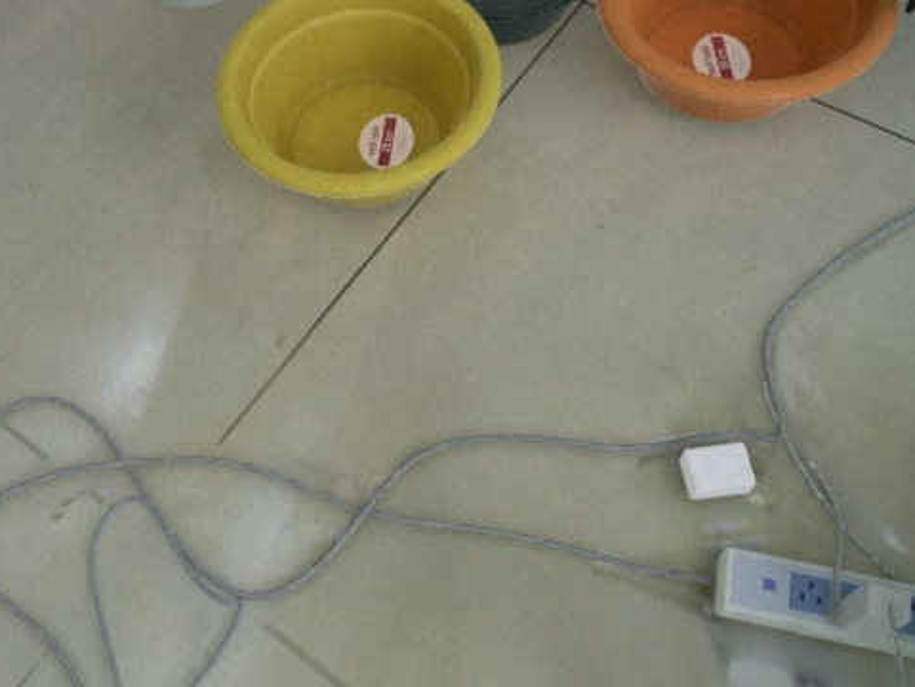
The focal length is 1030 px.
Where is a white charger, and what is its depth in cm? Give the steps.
Pixel: (729, 462)
Opposite edges: (682, 475), (750, 466)
Size in pixels = sqrt((750 - 682)**2 + (475 - 466)**2) = 69 px
Real size ~ 5.9 cm
Depth = focal length * real size / size in pixels = 1030 * 5.9 / 69 = 88.1 cm
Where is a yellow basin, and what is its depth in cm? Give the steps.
Pixel: (349, 138)
Opposite edges: (215, 103), (497, 103)
Size in pixels = 497 - 215 = 282 px
Real size ~ 29.0 cm
Depth = focal length * real size / size in pixels = 1030 * 29.0 / 282 = 105.9 cm
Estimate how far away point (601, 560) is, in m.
0.924
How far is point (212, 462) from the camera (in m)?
1.011
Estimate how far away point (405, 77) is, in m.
1.197
